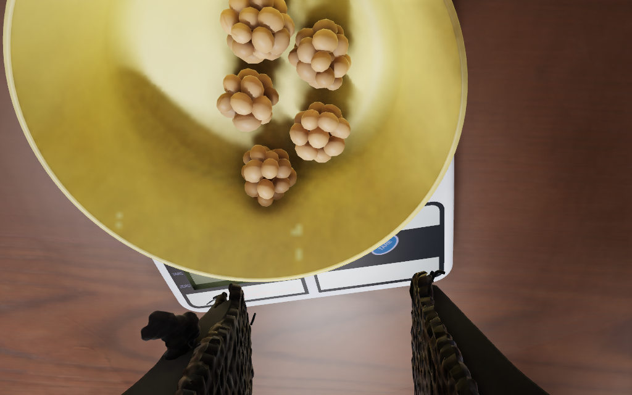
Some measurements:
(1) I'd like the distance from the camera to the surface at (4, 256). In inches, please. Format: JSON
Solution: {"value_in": 10.5}
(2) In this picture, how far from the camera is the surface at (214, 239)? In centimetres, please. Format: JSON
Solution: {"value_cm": 16.5}
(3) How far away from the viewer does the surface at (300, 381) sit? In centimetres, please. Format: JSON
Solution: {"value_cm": 33.2}
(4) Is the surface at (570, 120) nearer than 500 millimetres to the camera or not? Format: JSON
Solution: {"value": true}
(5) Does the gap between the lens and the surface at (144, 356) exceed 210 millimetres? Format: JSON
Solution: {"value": true}
